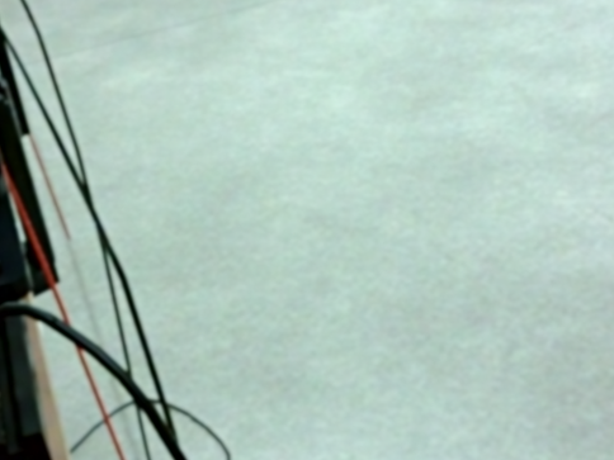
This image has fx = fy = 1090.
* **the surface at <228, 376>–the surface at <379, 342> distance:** 0.24m
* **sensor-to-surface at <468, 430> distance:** 1.48m
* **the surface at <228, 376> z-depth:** 1.64m
